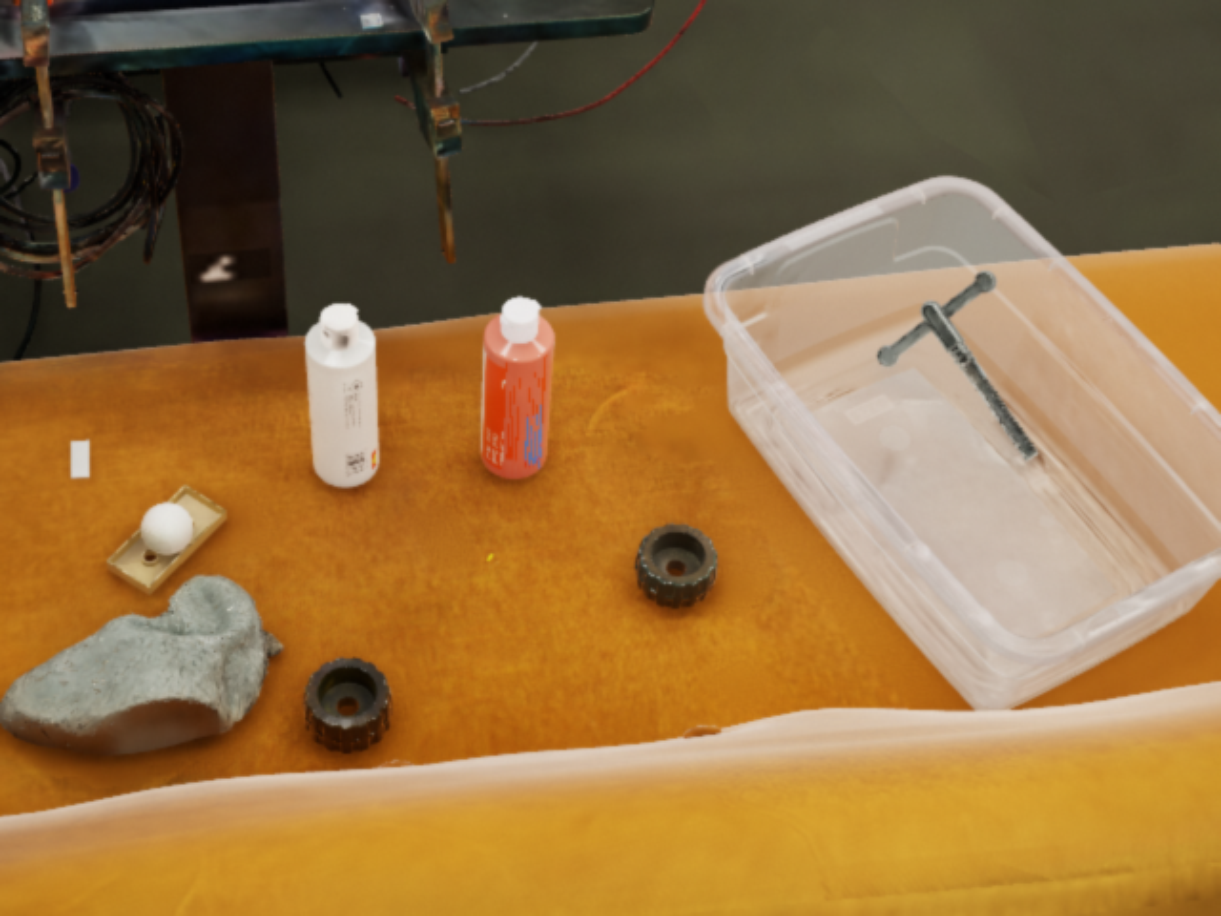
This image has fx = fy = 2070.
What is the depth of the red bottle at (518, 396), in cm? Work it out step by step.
Real span ≈ 5.0 cm
Opposite edges: (483, 395), (551, 397)
Apparent span = √((551 − 483)² + (397 − 395)²) = 68 px
Distance from the camera = focal length × real span ÷ apparent span = 2070 × 5.0 ÷ 68 = 152.2 cm
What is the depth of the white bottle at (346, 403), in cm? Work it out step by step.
Real span ≈ 4.9 cm
Opposite edges: (309, 405), (377, 402)
Apparent span = √((377 − 309)² + (405 − 402)²) = 68 px
Distance from the camera = focal length × real span ÷ apparent span = 2070 × 4.9 ÷ 68 = 149.2 cm
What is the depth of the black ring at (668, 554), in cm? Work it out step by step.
Real span ≈ 6.3 cm
Opposite edges: (676, 525), (676, 608)
Apparent span = 608 − 525 = 83 px
Distance from the camera = focal length × real span ÷ apparent span = 2070 × 6.3 ÷ 83 = 157.1 cm
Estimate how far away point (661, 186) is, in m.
2.498
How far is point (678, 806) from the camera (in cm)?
94.3
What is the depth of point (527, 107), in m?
2.579
